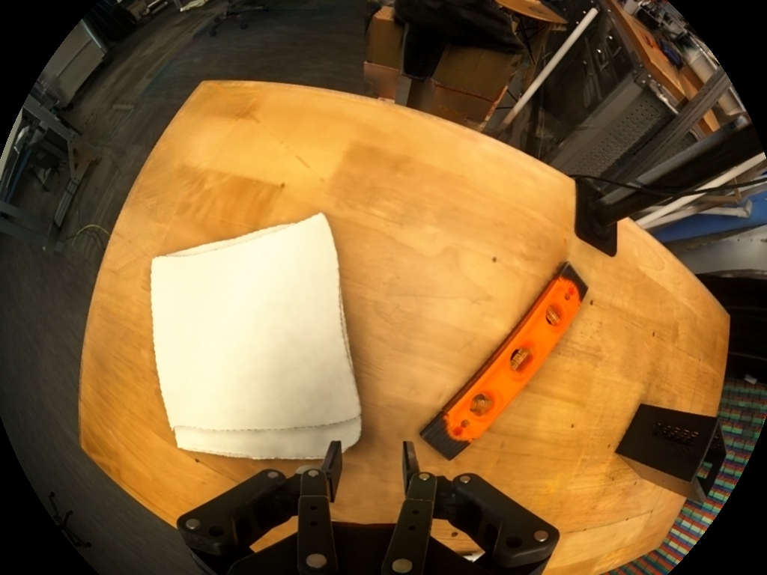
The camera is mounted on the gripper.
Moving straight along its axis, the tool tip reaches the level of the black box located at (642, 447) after five centimetres.
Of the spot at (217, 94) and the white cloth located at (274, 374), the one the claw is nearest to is the white cloth located at (274, 374).
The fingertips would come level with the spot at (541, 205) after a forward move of eleven centimetres.
